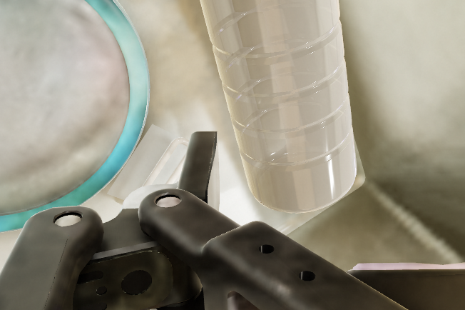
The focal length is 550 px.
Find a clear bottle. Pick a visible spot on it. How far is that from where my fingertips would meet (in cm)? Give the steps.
Where the fingertips would meet: pixel (363, 142), depth ~ 16.7 cm
Clear bottle: pixel (250, 3), depth ~ 24.8 cm
Forward = object depth - fingertip depth = 24.8 - 16.7 = 8.1 cm
Right of the fingertips ~ -3.5 cm
Down from the fingertips ~ -6.3 cm
Straight-line distance = sqrt(forward**2 + right**2 + down**2) = sqrt(8.1**2 + (-3.5)**2 + (-6.3)**2) = 10.8 cm
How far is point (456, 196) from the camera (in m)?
0.299
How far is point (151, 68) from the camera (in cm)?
30.6
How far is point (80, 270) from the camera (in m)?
0.096
